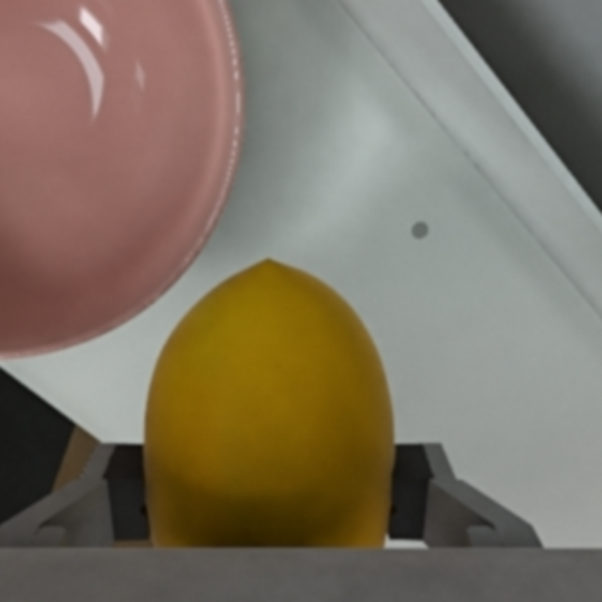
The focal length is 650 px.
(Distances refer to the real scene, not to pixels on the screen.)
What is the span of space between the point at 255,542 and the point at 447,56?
0.446ft

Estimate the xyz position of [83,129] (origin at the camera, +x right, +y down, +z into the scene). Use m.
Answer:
(-0.078, -0.061, 0.231)

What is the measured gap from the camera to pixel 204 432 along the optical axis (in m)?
0.128

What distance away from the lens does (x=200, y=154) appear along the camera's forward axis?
0.687 feet

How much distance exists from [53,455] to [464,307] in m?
0.454

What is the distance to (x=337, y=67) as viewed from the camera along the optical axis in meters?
0.241

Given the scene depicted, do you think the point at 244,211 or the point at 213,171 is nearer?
the point at 213,171

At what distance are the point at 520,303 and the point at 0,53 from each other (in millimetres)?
225

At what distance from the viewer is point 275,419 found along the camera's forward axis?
126 millimetres

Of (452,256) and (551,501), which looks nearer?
(452,256)

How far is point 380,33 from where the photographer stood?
222 mm

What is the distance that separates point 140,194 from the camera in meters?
0.226

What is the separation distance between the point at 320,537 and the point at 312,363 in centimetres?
3.8

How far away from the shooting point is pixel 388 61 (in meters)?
0.245

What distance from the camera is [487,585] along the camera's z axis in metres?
0.107

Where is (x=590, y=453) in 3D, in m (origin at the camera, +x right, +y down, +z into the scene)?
(0.140, 0.074, 0.319)

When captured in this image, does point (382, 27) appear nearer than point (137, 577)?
No
